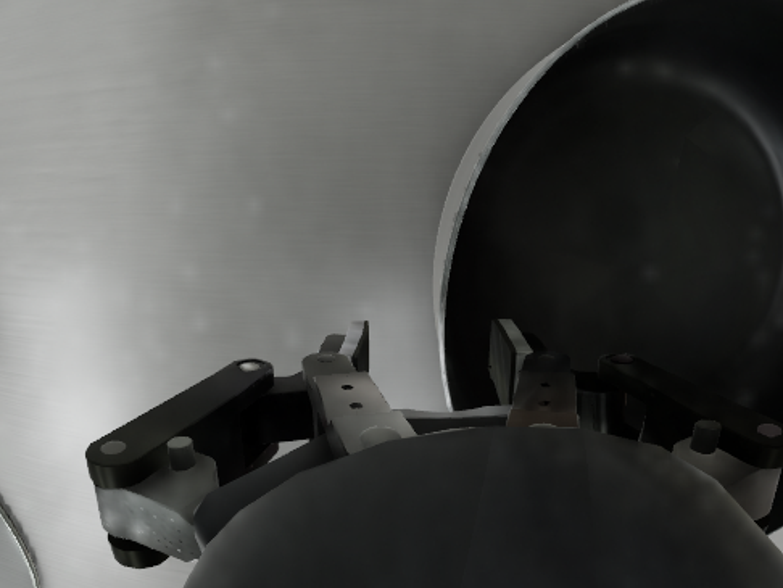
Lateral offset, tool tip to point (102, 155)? From here, 6.9 inches to the left.
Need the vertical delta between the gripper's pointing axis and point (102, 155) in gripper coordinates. 2.7 inches up relative to the gripper axis.
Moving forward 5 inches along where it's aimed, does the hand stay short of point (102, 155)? No
